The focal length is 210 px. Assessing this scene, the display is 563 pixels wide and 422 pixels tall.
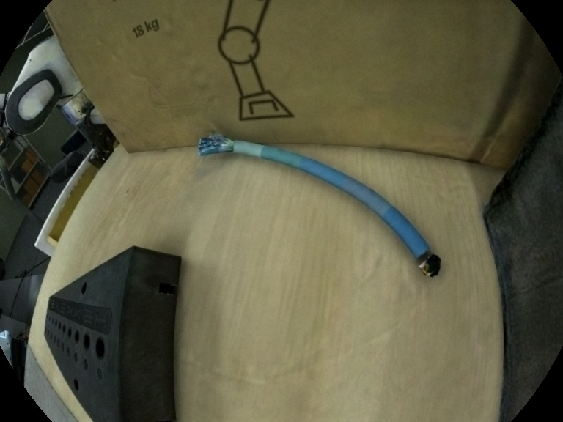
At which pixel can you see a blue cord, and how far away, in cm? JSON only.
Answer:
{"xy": [223, 146], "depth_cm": 19.5}

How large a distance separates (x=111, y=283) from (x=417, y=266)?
0.194 meters

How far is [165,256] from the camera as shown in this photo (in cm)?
13.1

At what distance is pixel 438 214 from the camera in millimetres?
137

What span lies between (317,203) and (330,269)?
52 mm

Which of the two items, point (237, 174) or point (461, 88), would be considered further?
point (237, 174)

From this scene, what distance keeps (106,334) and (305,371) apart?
11.5 cm

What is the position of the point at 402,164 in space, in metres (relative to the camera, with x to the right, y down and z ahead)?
(0.108, -0.042, 0.169)

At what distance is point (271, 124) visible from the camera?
18.5 cm

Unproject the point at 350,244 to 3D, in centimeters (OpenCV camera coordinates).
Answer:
(4.6, 2.2, 13.8)

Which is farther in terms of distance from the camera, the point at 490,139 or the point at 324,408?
the point at 490,139

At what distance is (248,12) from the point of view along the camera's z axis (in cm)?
9.8

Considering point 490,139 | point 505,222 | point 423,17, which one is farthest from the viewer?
point 490,139

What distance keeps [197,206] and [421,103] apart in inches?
8.09

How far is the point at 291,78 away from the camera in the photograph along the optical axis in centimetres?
14.2

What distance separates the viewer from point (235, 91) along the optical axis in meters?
0.159

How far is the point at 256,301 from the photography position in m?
0.126

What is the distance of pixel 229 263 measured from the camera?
14.3 cm
